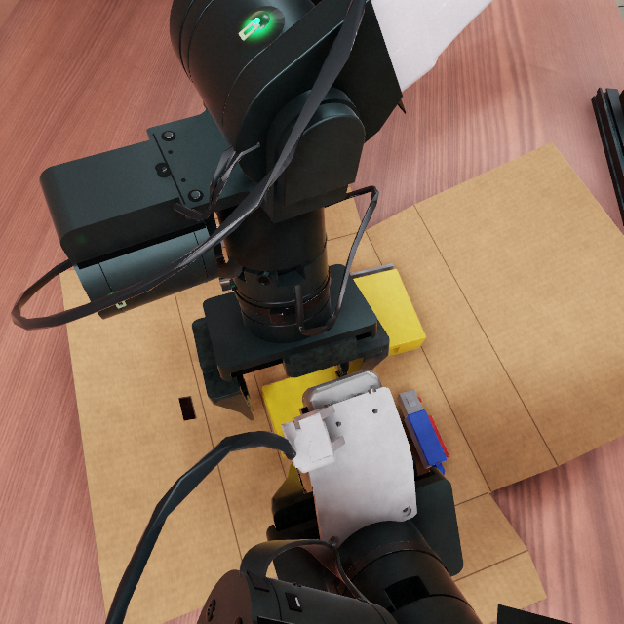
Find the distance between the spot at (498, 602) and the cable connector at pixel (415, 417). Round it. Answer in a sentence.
My estimate is 13 cm.
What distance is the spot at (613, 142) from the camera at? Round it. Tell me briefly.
Somewhere near 53 cm.
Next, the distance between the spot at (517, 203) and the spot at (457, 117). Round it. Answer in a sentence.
They're about 19 cm apart.
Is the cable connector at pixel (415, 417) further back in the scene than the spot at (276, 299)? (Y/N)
Y
